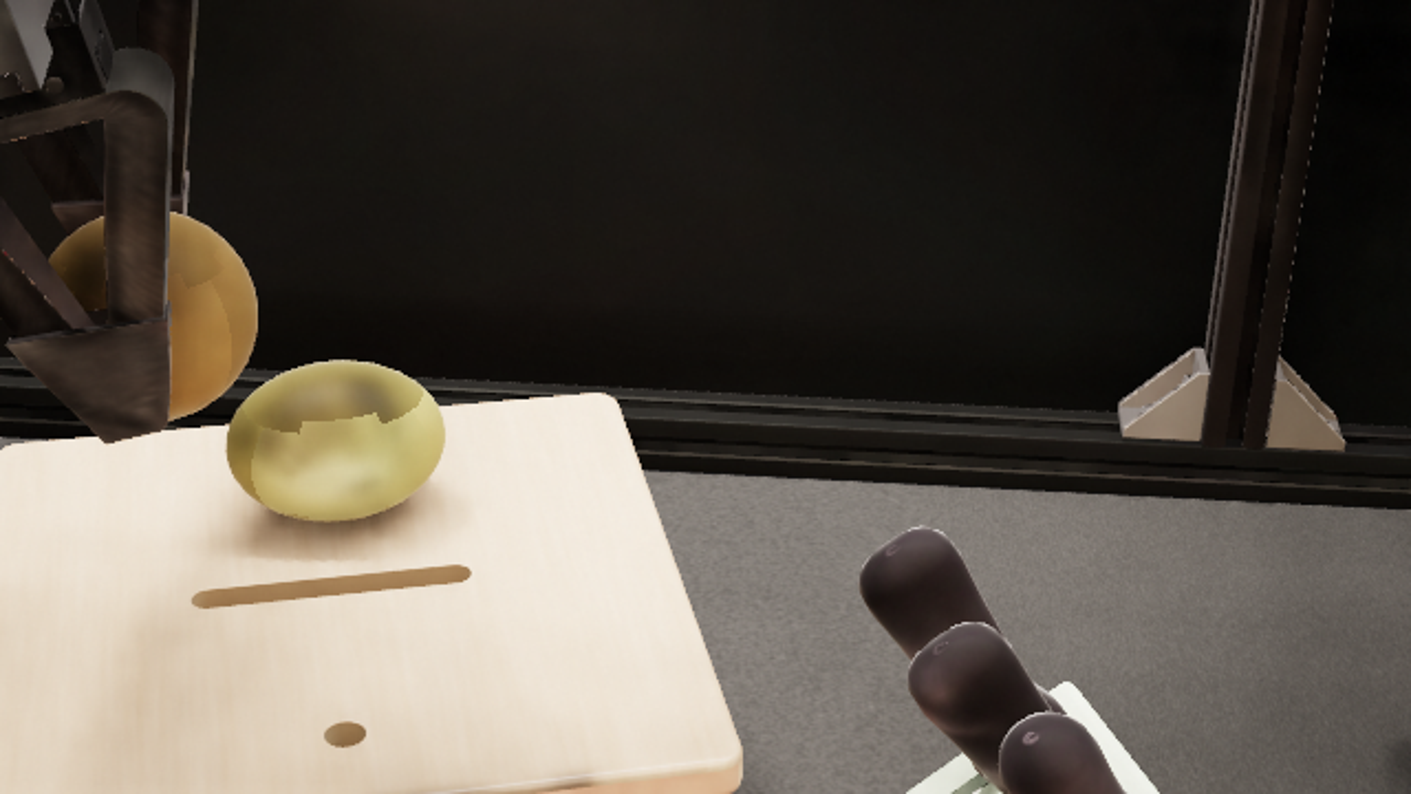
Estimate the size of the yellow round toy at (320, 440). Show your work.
Physical size ≈ 4.7 cm
Opposite edges: (227, 440), (444, 440)
Size in pixels = 444 - 227 = 217 px
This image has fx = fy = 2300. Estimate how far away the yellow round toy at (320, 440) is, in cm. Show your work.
Distance = focal length × physical size / size in pixels = 2300 × 4.7 / 217 = 49.8 cm
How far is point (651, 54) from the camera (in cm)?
70.8
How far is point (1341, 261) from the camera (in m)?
0.73
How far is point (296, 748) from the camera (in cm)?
45.0
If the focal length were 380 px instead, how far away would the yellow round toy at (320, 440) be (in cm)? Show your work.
Distance = focal length × physical size / size in pixels = 380 × 4.7 / 217 = 8.2 cm
